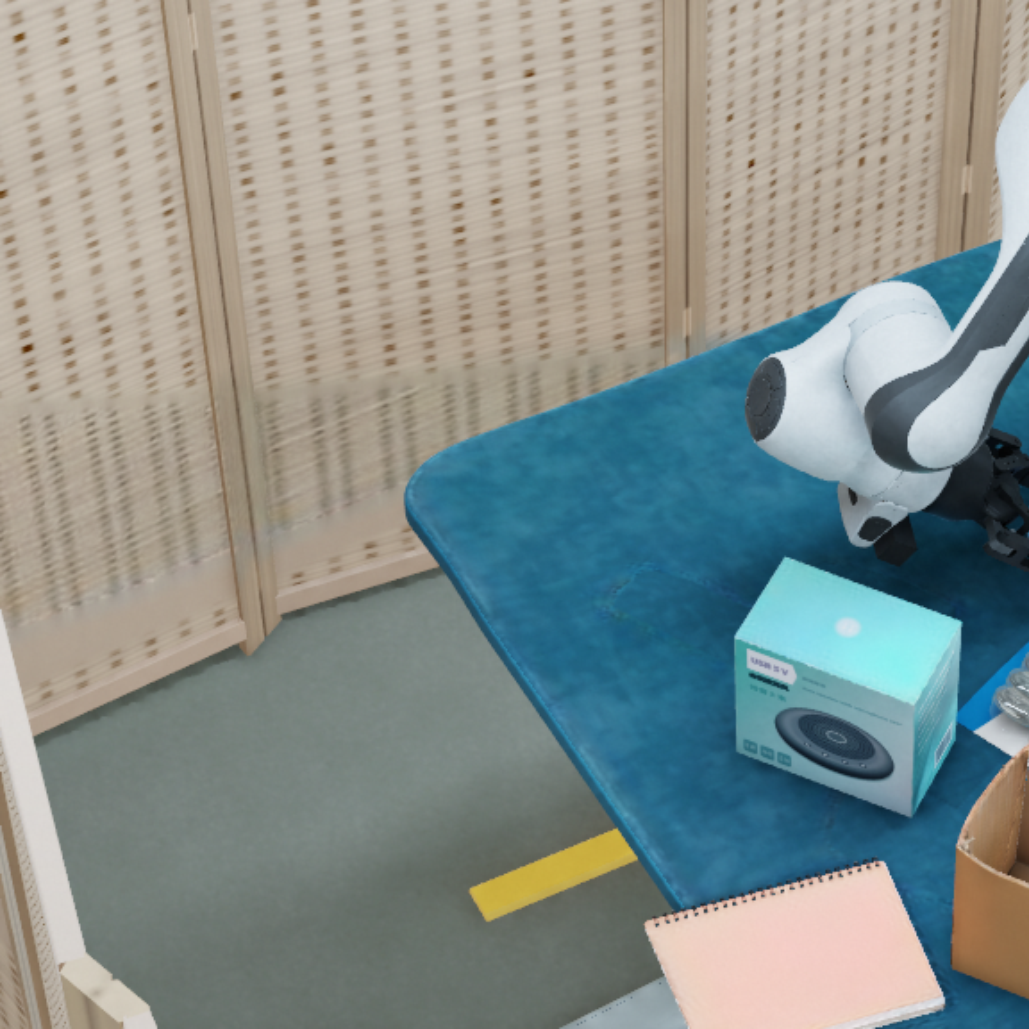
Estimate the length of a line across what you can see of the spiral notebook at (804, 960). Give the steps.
Physical size ≈ 20.3 cm
Opposite edges: (673, 996), (914, 931)
Size in the image = √((914 - 673)² + (996 - 931)²) = 250 px
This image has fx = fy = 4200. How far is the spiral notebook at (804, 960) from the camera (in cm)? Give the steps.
Depth = focal length · physical size / size in the image = 4200 · 20.3 / 250 = 341.0 cm
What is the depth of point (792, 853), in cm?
344.7
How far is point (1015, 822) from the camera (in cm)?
339.9
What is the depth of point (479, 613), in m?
3.606
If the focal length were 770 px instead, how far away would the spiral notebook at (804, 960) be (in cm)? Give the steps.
Depth = focal length · physical size / size in the image = 770 · 20.3 / 250 = 62.5 cm
